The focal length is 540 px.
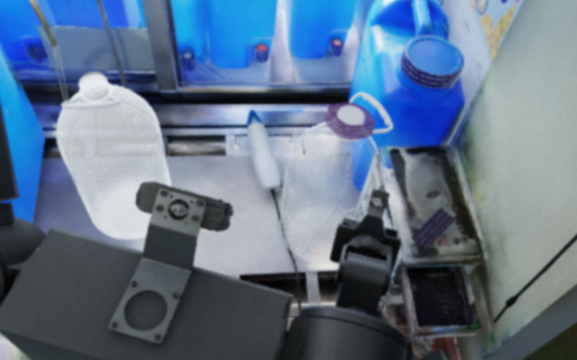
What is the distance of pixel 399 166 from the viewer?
109.4 centimetres

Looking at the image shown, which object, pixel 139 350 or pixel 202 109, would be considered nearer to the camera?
pixel 139 350

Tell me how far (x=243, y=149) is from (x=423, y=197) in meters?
0.529

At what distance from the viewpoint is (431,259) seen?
964mm

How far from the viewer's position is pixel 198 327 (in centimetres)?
51.2

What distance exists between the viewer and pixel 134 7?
4.930 feet

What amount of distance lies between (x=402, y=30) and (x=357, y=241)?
0.587 meters

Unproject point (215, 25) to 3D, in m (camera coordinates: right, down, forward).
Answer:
(-0.189, -0.402, 1.406)

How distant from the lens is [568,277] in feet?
2.395

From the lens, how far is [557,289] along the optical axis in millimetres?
757

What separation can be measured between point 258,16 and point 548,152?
844mm

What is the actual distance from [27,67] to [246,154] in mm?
618

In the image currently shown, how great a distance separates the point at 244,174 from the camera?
135.0 cm

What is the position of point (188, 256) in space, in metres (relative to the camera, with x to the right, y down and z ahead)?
(-0.099, 0.076, 0.537)

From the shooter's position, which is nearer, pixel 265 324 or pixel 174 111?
pixel 265 324

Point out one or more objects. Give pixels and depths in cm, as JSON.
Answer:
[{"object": "clear water bottle", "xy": [338, 190], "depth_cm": 97.9}]

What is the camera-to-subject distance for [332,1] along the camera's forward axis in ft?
4.627

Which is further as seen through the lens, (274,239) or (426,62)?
(274,239)
